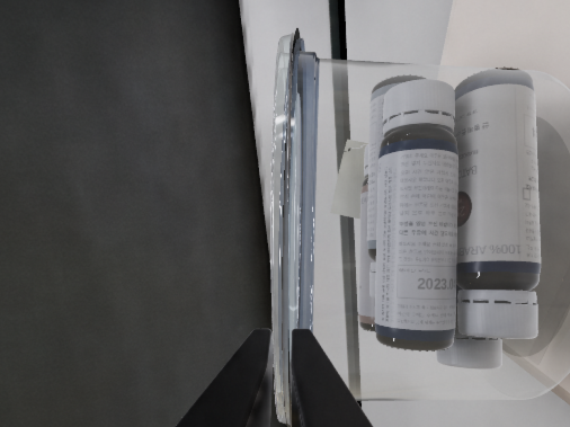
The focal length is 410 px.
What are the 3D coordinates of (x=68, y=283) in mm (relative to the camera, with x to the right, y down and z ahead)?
(-211, 73, 399)

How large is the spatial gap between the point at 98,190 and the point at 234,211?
140 millimetres

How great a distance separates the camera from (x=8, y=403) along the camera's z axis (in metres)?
0.389

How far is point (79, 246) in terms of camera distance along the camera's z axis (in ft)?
1.308

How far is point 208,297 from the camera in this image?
0.470 meters

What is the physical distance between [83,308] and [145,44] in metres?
0.261

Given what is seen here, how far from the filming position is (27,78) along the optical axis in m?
0.363

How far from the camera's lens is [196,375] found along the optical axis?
0.478 m

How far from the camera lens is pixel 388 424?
1.082ft

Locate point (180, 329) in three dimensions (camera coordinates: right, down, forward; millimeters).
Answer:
(-120, 138, 460)

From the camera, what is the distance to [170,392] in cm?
46.6

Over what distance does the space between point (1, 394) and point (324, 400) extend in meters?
0.452

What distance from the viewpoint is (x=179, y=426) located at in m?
0.059

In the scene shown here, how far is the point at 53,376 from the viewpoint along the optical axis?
40.4 centimetres

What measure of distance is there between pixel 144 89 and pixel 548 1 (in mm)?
345

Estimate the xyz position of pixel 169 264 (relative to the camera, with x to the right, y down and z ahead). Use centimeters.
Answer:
(-12.5, 6.0, 44.2)
